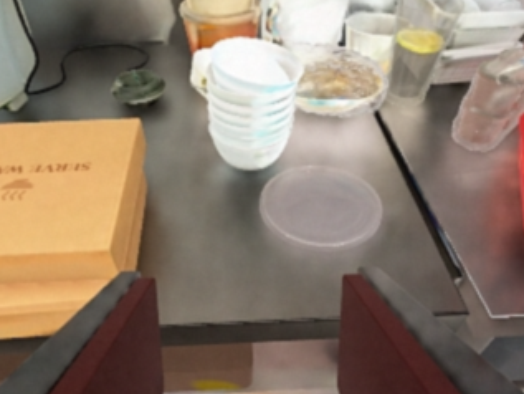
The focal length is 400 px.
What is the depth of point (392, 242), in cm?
44.3
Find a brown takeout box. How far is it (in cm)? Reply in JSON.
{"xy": [20, 216], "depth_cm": 36.2}
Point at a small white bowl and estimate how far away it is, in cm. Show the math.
Position in the image: (230, 68)
Opposite edges: (211, 63), (303, 71)
Size in pixels = √((303 - 211)² + (71 - 63)²) = 92 px
Physical size ≈ 10.9 cm
Depth = focal length · physical size / size in pixels = 400 · 10.9 / 92 = 47.4 cm
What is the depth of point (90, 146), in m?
0.436
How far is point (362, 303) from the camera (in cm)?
5.8
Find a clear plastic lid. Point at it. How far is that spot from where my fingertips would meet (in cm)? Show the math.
Where the fingertips would meet: at (249, 334), depth ≈ 7.3 cm
Clear plastic lid: at (313, 194), depth ≈ 49.6 cm
Forward = object depth - fingertip depth = 49.6 - 7.3 = 42.3 cm
Right of the fingertips ≈ 8.7 cm
Down from the fingertips ≈ -7.8 cm
Straight-line distance = √(forward² + right² + down²) = √(42.3² + 8.7² + (-7.8)²) = 43.9 cm
